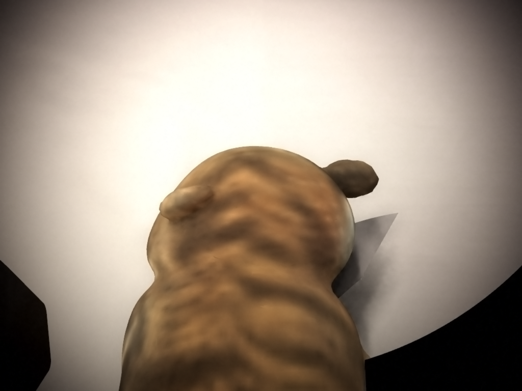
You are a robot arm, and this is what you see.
Tell me how much farther the gripper must advance to line up with the point at (325,67). In mm, please. 174
Can you tell how far the point at (120,219) is from the camera (mm)? 223
From the jaws, how far left or right is the point at (120,219) (mm)? 52 left
